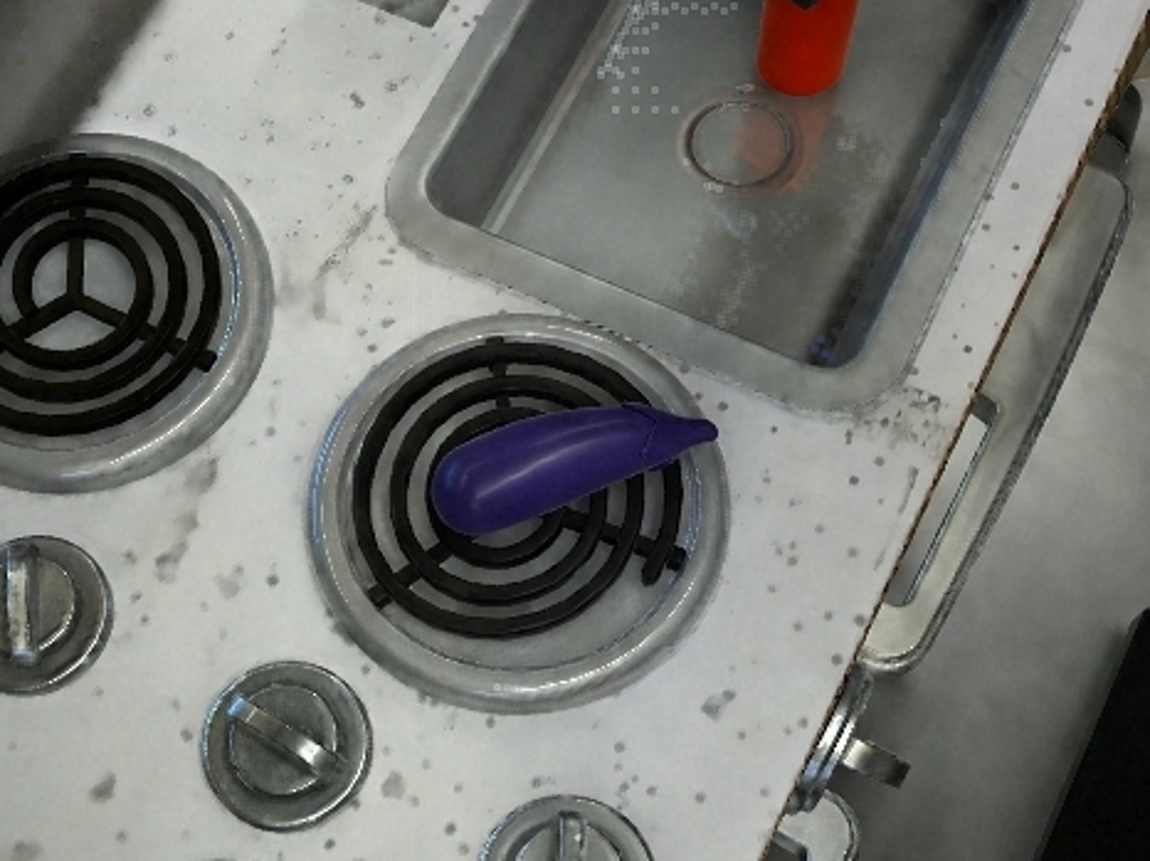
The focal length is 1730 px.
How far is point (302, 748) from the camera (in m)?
0.515
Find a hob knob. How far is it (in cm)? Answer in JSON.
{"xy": [28, 630], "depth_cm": 53.8}
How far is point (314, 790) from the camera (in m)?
0.524
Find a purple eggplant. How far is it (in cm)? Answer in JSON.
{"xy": [541, 450], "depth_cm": 51.1}
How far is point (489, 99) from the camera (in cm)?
62.2
